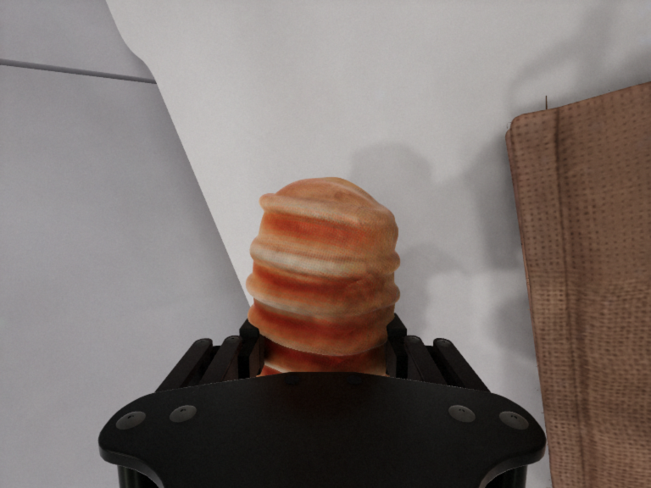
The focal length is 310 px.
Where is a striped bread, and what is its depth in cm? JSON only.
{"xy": [351, 267], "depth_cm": 10.1}
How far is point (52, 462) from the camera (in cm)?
20.1
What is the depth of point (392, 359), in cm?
10.9
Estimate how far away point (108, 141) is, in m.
0.274
